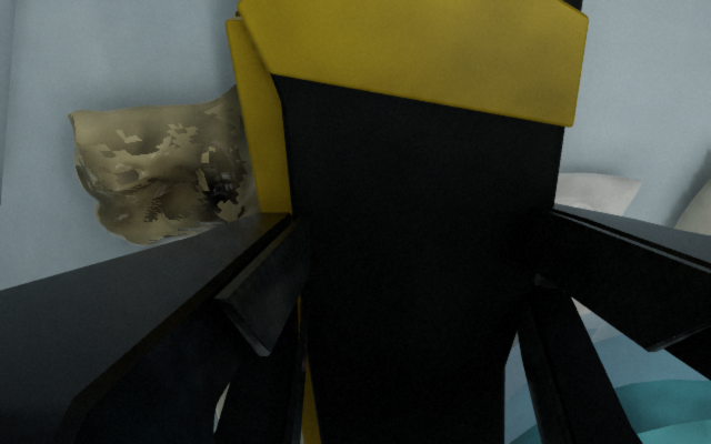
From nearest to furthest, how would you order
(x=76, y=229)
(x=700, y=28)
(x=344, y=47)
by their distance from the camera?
(x=344, y=47), (x=700, y=28), (x=76, y=229)

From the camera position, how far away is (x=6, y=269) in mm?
147

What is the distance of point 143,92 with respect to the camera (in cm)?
12.8

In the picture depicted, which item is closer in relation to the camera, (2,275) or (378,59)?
(378,59)

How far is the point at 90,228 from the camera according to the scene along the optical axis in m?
0.142

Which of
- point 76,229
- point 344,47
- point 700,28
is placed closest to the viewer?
point 344,47

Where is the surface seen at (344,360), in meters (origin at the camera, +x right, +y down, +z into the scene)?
(-0.002, 0.022, 0.099)

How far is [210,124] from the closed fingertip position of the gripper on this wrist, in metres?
0.047

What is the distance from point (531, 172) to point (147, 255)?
5.2cm

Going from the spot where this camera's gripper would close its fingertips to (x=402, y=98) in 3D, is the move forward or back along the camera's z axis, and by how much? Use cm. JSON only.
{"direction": "back", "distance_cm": 2.3}

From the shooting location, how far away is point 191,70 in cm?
12.6

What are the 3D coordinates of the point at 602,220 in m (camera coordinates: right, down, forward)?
(0.029, 0.000, 0.074)

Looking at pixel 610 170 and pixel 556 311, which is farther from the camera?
pixel 610 170

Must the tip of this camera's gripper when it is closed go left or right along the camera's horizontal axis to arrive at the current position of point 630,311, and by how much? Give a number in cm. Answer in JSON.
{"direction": "right", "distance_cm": 1.7}

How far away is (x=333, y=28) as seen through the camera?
7.5 cm

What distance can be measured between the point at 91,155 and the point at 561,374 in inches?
3.57

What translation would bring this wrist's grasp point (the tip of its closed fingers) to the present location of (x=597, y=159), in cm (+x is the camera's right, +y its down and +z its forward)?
(4.2, -1.8, 3.1)

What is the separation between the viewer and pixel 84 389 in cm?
2.7

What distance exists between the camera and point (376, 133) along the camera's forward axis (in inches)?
3.24

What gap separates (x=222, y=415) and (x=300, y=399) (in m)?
0.011

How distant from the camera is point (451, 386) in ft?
0.335

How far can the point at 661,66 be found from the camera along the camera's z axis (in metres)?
0.125

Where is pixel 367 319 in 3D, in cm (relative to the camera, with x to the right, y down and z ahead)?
(0.2, 1.5, 9.6)

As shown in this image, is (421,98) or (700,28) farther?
(700,28)

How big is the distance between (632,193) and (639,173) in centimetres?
1.0
